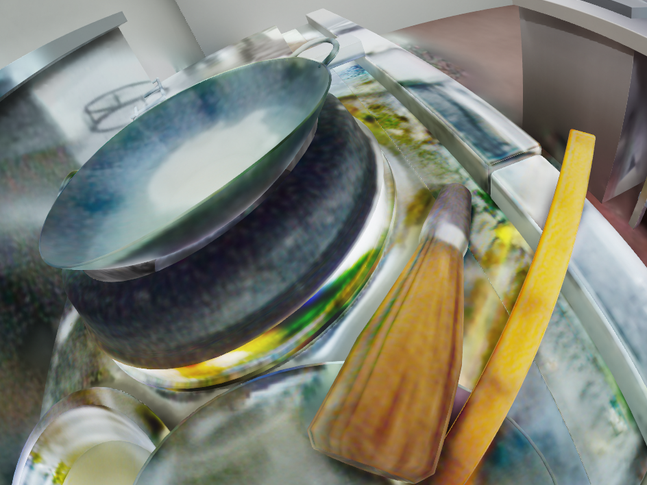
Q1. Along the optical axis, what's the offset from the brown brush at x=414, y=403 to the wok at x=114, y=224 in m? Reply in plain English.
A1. The wok at x=114, y=224 is farther by 0.251 m.

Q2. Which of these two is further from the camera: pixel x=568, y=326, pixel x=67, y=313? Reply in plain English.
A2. My answer is pixel x=67, y=313.

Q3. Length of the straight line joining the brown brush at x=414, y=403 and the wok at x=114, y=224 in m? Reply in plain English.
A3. Straight line: 0.465 m.

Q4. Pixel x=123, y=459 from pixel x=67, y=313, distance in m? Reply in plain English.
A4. Approximately 0.373 m.

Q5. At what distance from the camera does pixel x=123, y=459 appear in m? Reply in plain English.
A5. The depth is 0.281 m.

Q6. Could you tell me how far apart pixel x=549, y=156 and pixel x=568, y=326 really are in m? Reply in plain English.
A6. That's roughly 1.501 m.

